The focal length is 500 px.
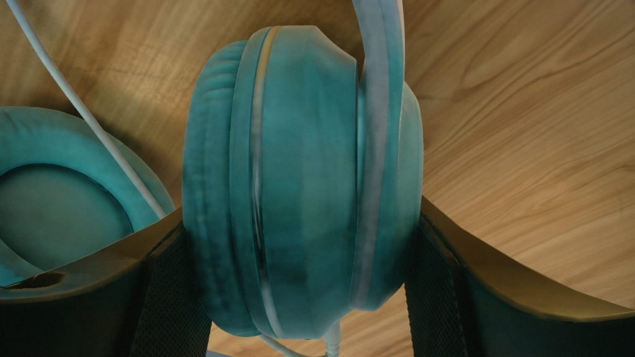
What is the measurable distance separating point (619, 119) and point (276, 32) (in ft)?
0.421

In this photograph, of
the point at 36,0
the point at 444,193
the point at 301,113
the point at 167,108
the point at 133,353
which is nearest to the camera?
the point at 133,353

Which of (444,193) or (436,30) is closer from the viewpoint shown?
(436,30)

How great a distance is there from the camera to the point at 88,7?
150 millimetres

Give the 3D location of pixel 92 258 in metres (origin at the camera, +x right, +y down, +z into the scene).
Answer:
(-0.041, 0.014, 0.090)

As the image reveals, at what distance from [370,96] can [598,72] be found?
97mm

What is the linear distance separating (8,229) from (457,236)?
0.424 ft

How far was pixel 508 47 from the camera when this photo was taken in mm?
153

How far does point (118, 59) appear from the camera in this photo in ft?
0.543

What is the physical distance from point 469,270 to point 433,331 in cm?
2.5

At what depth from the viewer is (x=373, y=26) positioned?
0.094 metres

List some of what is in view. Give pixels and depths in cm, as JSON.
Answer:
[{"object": "white headphone cable", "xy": [46, 56], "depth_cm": 15.2}]

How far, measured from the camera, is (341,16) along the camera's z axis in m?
0.148

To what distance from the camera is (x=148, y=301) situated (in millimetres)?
88

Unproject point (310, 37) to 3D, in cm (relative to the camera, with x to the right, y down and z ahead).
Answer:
(-0.2, -3.3, 11.7)

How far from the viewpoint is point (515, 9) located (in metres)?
0.143

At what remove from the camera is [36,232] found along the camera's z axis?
0.154 m
